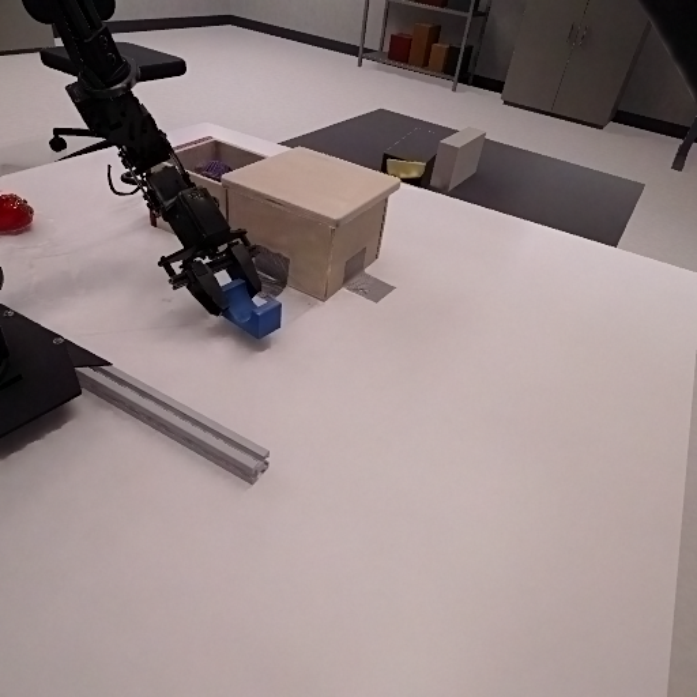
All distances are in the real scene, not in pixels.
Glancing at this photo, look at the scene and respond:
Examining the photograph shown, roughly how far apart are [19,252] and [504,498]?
56.8 centimetres

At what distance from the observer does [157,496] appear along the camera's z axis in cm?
37.2

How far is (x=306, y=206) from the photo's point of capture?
52.9 centimetres

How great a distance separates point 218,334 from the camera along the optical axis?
1.710 feet

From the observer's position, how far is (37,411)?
0.386 metres

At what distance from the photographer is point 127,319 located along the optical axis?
20.56 inches

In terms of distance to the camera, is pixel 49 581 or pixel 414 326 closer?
pixel 49 581

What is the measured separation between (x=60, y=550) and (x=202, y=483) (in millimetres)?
95

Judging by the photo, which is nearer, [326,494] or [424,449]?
[326,494]

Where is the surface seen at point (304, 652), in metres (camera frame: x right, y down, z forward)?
(-0.025, 0.175, 0.304)

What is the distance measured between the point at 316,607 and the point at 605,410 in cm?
33.3

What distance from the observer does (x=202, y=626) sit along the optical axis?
30.8 centimetres

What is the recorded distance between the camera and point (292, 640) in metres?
0.309

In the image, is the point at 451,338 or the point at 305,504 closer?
the point at 305,504

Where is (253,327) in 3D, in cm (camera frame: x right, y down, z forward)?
(-8.7, -1.9, 48.8)

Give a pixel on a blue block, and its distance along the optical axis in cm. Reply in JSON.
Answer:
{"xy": [234, 290], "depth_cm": 50.9}

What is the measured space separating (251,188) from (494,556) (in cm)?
41.2

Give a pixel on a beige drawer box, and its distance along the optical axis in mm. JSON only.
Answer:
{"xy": [304, 215], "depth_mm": 530}

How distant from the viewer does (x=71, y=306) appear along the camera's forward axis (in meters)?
0.527
